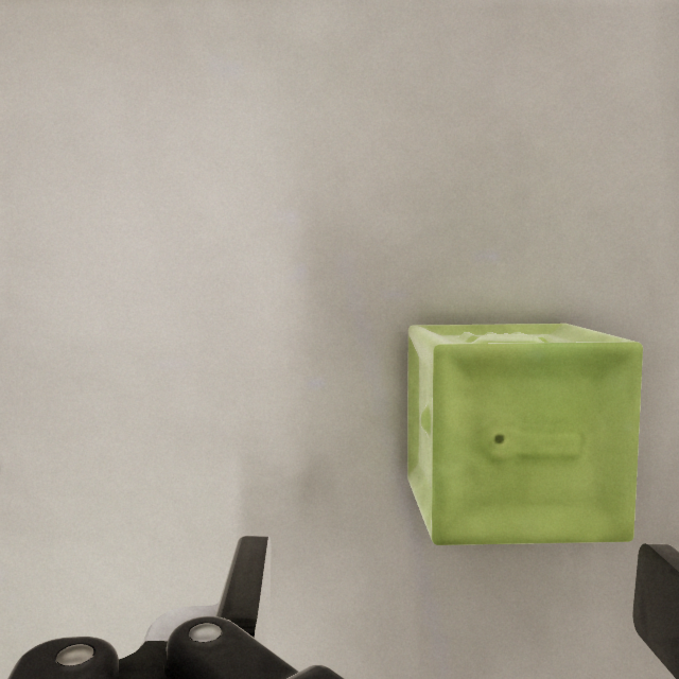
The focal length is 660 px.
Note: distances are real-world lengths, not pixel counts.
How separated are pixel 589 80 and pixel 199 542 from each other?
202mm

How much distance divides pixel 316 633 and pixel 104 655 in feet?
0.496

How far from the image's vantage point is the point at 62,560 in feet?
0.752

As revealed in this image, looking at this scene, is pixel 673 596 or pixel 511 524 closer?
pixel 673 596

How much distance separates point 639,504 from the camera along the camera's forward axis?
231 mm

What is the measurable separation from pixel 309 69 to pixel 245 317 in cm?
8.2

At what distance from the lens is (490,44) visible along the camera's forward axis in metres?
0.212

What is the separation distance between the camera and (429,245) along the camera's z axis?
219mm

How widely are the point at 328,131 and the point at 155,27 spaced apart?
0.207 ft

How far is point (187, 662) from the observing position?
9.7 centimetres

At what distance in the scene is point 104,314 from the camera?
21.9cm

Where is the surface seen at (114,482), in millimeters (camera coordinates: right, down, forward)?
(-77, 49, 226)

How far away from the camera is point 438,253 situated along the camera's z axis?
0.720ft

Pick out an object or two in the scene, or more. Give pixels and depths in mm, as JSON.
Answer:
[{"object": "light green cube", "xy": [474, 455], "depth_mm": 175}]

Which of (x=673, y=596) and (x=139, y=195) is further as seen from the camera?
(x=139, y=195)

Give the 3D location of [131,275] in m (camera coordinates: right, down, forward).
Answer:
(-0.069, -0.021, 0.218)

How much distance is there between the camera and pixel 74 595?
0.757 feet

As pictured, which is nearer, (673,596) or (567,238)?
(673,596)
